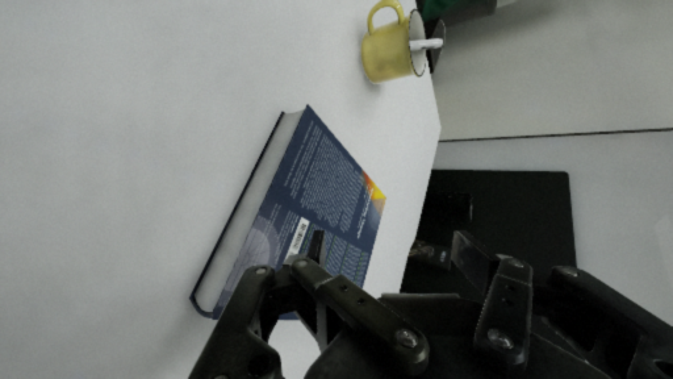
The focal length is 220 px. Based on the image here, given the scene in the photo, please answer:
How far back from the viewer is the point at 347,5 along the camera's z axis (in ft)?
1.142

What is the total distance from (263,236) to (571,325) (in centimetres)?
19.5

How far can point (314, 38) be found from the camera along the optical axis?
295 mm

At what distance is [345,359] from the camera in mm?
63

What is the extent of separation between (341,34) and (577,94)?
150.3 cm

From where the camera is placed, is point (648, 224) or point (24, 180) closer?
point (24, 180)

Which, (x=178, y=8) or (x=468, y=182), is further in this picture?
(x=468, y=182)

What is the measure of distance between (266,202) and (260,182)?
0.029 metres

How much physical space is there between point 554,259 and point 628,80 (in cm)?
104.3

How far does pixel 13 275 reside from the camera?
12.2 centimetres

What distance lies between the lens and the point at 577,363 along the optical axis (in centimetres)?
6.1

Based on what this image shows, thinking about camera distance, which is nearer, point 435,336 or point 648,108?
point 435,336

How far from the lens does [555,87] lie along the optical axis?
1240 mm

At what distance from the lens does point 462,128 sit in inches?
53.57

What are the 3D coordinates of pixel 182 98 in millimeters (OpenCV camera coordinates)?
(-124, -73, 180)

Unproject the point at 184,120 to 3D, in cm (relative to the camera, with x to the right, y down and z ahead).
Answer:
(-12.3, -5.6, 18.2)

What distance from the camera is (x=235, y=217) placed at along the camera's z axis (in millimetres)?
214
